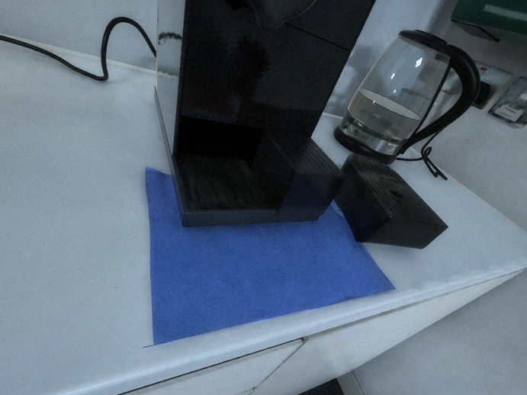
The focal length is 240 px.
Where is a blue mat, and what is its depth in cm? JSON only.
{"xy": [275, 281], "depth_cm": 22.8}
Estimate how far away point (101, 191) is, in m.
0.24
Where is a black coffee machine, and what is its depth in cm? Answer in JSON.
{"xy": [225, 130], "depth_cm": 33.7}
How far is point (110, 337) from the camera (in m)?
0.15
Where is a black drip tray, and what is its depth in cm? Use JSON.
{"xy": [377, 210], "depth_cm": 28.7}
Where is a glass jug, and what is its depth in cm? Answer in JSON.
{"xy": [402, 95], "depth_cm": 48.4}
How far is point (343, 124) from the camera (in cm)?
58.2
